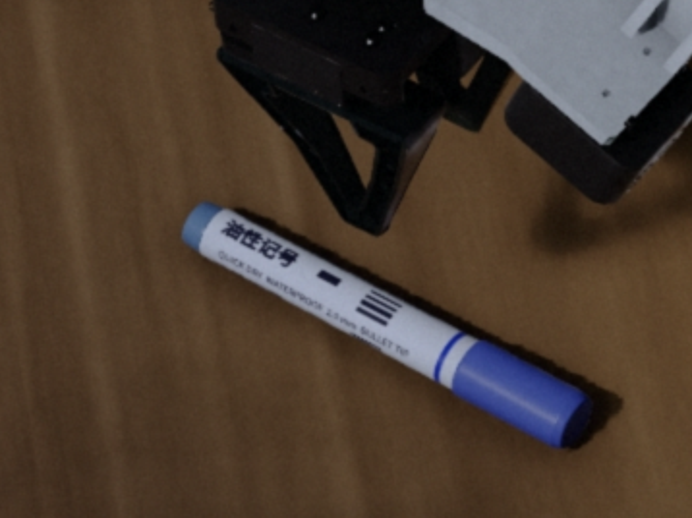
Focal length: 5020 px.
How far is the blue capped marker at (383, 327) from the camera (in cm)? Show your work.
Physical size ≈ 1.8 cm
Edge pixels: (373, 347), (399, 297)
Size in the image = √((399 - 373)² + (347 - 297)²) = 56 px
Depth = focal length × physical size / size in the image = 5020 × 1.8 / 56 = 161.4 cm
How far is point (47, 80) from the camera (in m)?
1.637
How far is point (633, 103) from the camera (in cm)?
139.2
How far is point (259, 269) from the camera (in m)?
1.566
